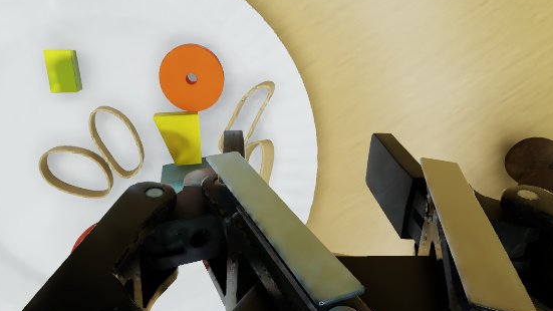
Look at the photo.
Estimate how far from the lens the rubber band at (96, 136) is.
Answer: Depth: 0.244 meters.
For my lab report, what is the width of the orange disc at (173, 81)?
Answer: I'd put it at 0.034 meters.
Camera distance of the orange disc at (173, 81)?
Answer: The orange disc at (173, 81) sits about 0.238 meters away.
